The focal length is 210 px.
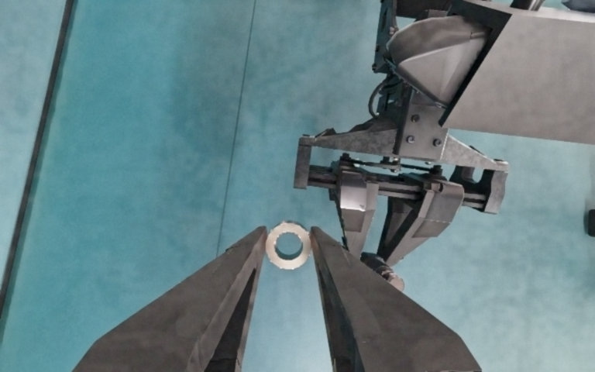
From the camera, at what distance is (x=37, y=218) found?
0.259 meters

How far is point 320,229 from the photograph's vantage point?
11.7cm

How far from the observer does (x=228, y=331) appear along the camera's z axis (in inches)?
3.34

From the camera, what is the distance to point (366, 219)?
6.16 inches

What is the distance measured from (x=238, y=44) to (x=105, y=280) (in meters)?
0.331

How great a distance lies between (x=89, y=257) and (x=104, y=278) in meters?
0.031

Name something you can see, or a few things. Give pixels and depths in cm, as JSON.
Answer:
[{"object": "thick silvery-white ring", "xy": [296, 258], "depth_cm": 11.6}]

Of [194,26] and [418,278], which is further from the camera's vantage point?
[194,26]

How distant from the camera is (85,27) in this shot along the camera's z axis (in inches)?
10.91

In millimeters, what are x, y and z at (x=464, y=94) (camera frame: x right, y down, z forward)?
(48, -26, 61)

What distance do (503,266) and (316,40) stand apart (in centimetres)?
36.1

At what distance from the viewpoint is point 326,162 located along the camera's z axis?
10.45 inches

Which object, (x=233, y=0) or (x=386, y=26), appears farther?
(x=233, y=0)

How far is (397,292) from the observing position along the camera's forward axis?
6.5cm

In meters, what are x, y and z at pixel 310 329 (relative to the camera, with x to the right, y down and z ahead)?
(0.015, 0.168, 0.251)

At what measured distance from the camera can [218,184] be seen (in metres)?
0.263

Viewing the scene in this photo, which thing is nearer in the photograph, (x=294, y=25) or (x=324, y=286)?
(x=324, y=286)

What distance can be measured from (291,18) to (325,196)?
0.235m
